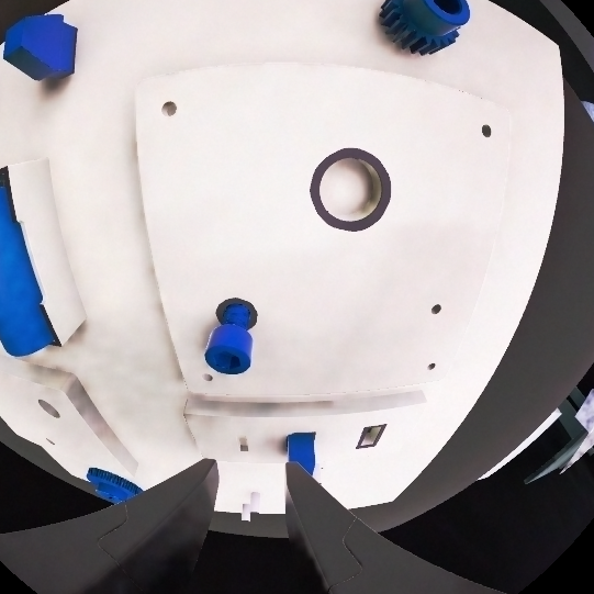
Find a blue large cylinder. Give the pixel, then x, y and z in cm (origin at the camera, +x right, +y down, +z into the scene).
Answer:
(0, 289), at (-9.4, 0.0, 5.0)

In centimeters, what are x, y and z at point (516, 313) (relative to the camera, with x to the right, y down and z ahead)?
(11.0, 1.0, 10.6)

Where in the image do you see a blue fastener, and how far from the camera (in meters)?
(235, 351), 0.066 meters

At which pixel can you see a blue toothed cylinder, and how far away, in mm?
(425,27), 40 mm

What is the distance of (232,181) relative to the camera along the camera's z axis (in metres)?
0.06

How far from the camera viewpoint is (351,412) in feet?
0.38

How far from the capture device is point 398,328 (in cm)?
9.0

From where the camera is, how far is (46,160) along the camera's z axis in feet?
0.18

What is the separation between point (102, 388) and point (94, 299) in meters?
0.06

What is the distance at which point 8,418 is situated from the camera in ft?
0.41

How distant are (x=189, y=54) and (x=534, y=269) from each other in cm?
15.7

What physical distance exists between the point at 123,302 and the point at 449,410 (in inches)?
7.04

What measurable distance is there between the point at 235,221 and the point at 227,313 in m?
0.03

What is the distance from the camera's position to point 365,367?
0.324 ft

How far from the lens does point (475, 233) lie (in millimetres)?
74

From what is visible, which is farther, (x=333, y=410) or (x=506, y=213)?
(x=333, y=410)

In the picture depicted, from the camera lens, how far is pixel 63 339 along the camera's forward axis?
7.4 cm

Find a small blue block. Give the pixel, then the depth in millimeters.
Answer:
(57,64), 35 millimeters

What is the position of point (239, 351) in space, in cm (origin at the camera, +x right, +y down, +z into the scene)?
(-1.4, 1.4, 6.6)

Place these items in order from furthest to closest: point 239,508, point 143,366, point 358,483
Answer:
point 239,508 → point 358,483 → point 143,366

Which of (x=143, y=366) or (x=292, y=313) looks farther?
(x=143, y=366)
